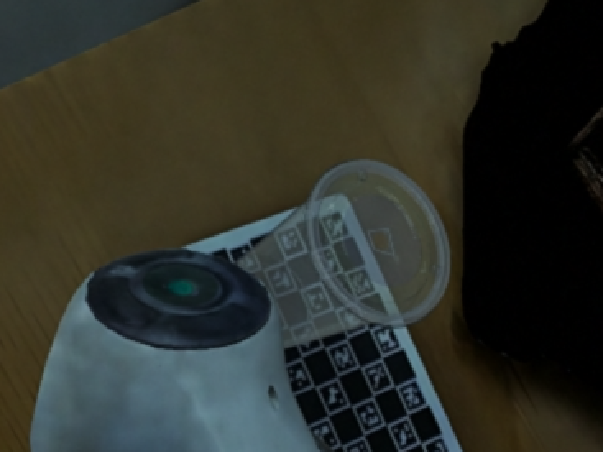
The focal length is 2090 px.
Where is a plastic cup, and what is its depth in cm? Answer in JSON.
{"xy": [342, 232], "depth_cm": 117.7}
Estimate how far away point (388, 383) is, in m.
1.319
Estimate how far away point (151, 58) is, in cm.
130.0
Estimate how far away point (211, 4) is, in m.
1.342
